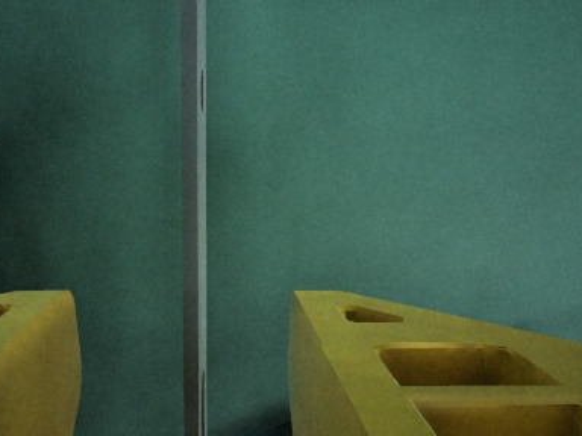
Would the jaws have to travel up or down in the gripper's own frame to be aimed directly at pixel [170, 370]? down
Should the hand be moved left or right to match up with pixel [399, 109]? right
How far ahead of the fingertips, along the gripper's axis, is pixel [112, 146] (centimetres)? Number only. 4
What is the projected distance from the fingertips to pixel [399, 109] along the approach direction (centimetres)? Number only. 4
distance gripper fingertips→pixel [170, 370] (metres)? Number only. 0.04
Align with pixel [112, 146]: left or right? left
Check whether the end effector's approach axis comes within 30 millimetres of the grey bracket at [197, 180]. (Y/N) Y
